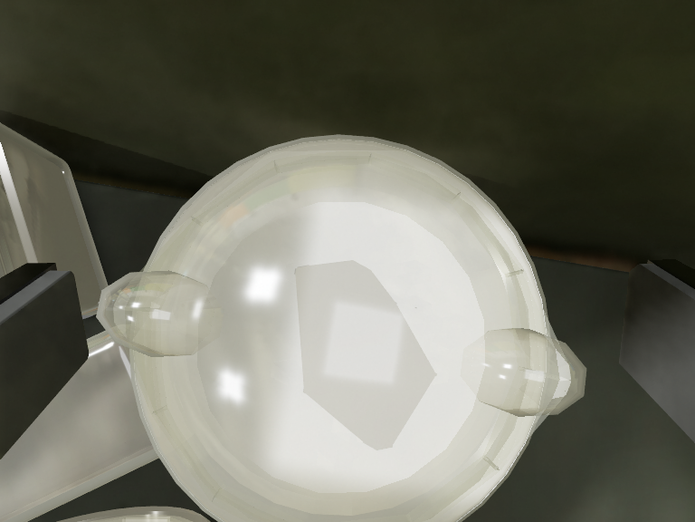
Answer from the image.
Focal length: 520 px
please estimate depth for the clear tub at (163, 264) 7.1 cm
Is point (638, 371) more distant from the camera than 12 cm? no
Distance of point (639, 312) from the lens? 7.4 cm
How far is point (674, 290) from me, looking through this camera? 6.6 cm
